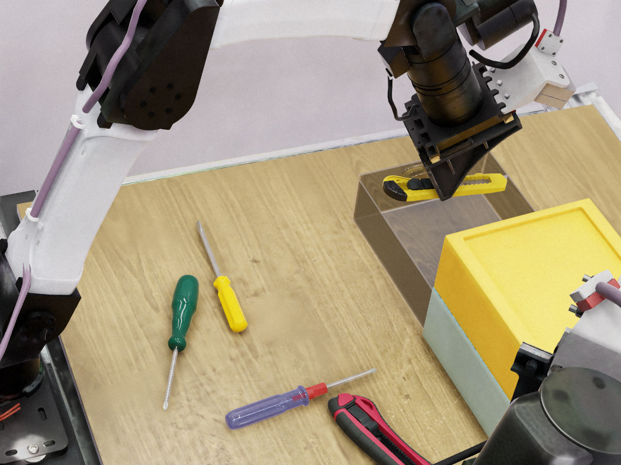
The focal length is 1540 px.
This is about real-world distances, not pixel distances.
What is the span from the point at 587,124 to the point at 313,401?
556mm

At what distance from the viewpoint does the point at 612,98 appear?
6.174ft

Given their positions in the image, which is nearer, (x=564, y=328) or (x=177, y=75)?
(x=177, y=75)

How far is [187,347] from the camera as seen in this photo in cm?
153.5

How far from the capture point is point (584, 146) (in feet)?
5.952

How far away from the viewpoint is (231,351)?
5.042 ft

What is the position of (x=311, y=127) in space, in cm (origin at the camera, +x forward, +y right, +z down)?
(181.0, 0.1, -12.3)

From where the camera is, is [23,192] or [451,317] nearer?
[451,317]

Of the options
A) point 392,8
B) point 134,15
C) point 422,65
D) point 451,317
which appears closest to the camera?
point 134,15

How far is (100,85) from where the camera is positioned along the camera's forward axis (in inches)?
48.78

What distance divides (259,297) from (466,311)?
0.780ft

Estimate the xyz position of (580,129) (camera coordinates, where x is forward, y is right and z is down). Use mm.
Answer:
(1835, 321, -122)

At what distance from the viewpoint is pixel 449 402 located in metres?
1.518

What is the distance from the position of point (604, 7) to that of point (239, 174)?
1.615ft

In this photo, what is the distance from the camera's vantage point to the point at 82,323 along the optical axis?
1.543 meters

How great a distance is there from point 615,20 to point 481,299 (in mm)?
557

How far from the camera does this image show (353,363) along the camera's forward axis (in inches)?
60.71
